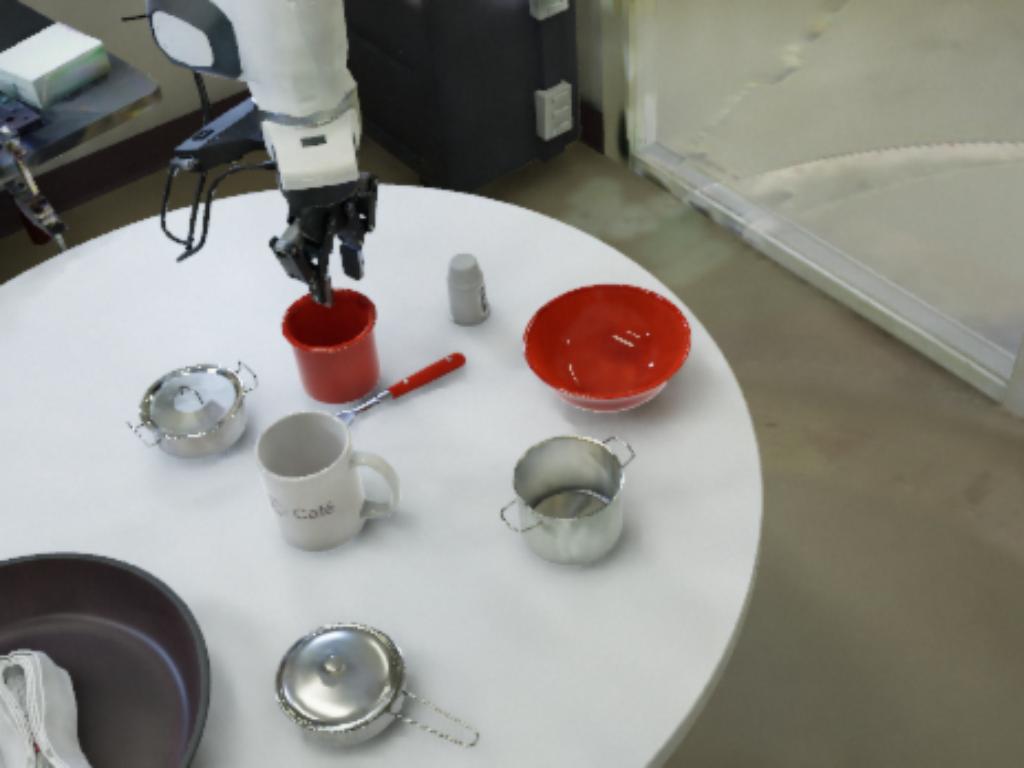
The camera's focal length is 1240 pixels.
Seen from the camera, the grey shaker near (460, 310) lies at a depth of 1.29 m.
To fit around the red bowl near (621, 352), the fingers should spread 0.16 m.
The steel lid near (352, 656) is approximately 0.10 m in width.
